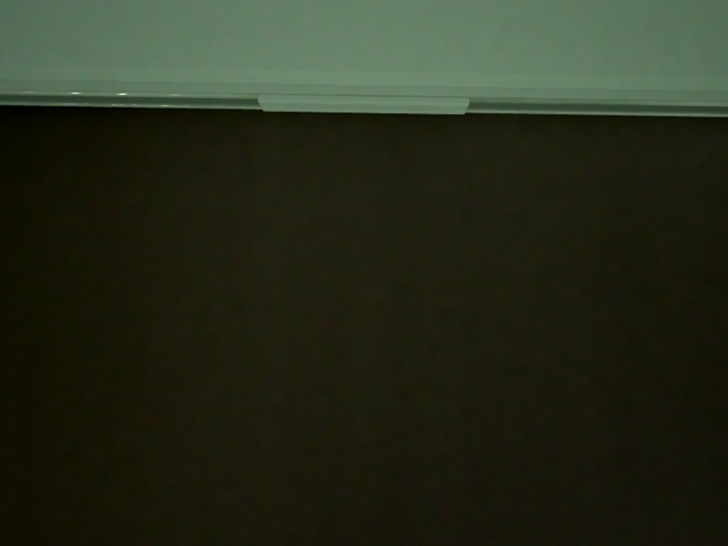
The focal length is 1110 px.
[request] the depth at point <41, 94>, in inches?
[reply] 7.9
[request] How far is point <647, 113> from me, looking through this camera, in inches?
[reply] 8.7
[request] How far away does point <191, 95> sit from the point where this was shot, in inches?
[reply] 7.9
[request] How far is point <85, 104> from where the picture was taken, in inches?
[reply] 8.7
[request] Camera distance of point <370, 95>, in inches?
[reply] 7.9
